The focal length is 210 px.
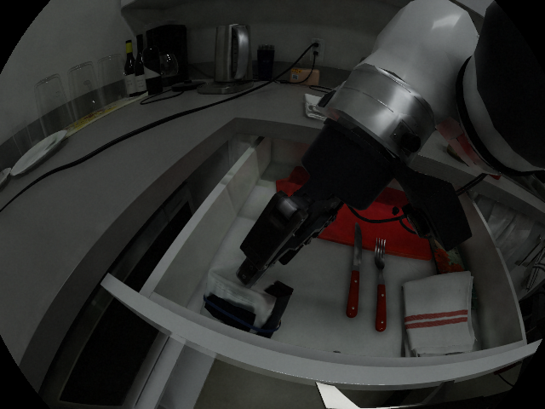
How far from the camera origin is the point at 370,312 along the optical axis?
29.1 cm

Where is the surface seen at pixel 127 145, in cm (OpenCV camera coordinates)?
(-27.9, -11.4, 32.1)

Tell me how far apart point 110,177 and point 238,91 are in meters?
0.533

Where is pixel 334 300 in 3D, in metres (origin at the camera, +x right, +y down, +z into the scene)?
(0.103, 0.160, 0.312)

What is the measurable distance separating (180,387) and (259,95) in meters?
1.141

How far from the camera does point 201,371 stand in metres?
0.621

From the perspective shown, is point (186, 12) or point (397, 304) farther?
point (186, 12)

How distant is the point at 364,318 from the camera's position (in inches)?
11.18

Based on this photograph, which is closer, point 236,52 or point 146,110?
point 146,110

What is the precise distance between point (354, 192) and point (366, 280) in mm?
269

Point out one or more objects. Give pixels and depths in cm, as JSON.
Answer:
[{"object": "red handled fork", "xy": [379, 314], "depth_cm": 27.7}, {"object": "folded towel", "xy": [438, 303], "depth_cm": 25.6}, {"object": "white plate", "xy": [45, 144], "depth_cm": 36.2}, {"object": "silver electric kettle", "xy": [235, 62], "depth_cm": 60.3}, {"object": "clear container", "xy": [107, 72], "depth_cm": 49.9}]

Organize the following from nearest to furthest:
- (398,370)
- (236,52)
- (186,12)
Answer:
(398,370) < (236,52) < (186,12)

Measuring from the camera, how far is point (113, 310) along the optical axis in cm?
24.2

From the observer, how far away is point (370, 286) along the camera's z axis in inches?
12.94

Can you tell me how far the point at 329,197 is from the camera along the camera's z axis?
0.158 m

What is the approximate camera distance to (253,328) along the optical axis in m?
0.219

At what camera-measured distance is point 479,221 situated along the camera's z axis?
32.1 centimetres

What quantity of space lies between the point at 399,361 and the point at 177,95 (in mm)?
882
